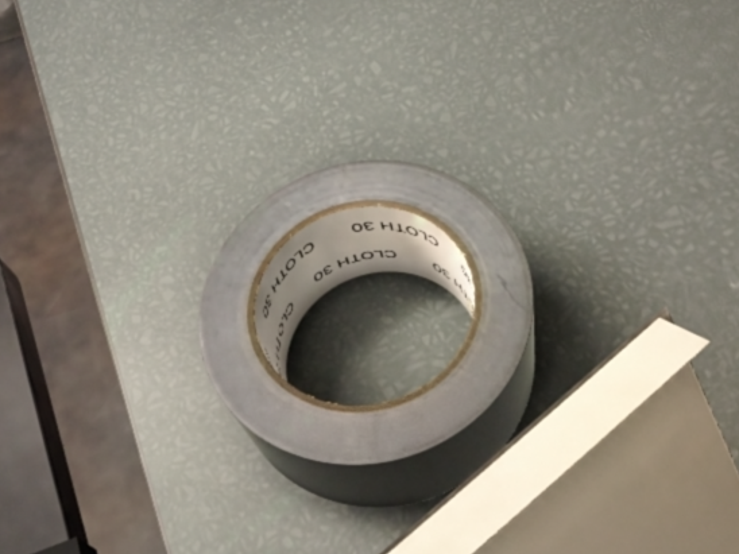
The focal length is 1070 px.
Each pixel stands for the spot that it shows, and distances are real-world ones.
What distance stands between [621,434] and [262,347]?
0.165m

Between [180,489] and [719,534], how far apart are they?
20.9cm

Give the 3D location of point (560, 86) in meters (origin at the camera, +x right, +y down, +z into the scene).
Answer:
(0.082, -0.081, 0.458)

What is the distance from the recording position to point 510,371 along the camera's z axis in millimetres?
346

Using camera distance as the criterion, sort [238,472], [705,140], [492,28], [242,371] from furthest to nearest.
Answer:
[492,28] > [705,140] > [238,472] > [242,371]

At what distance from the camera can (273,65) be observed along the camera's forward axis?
19.19 inches

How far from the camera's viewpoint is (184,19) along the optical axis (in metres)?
0.509

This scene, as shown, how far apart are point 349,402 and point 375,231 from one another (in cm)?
6.6

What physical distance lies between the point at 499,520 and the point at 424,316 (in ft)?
0.699

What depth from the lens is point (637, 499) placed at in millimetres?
243

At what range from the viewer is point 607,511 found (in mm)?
239

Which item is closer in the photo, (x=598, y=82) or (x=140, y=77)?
(x=598, y=82)

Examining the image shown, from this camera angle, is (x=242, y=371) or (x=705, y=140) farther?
(x=705, y=140)

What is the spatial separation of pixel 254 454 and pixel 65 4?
259 mm

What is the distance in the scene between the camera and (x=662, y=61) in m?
0.456

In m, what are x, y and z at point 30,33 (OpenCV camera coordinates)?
(-0.164, -0.118, 0.520)

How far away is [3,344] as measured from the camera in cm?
42.8

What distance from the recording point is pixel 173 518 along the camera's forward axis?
39.3 cm

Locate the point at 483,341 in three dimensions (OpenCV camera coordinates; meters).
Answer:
(0.038, 0.021, 0.353)

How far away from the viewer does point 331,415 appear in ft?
1.143

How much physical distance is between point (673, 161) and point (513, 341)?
0.428 ft

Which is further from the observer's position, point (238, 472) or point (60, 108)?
point (60, 108)

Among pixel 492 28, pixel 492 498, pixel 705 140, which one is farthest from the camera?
pixel 492 28
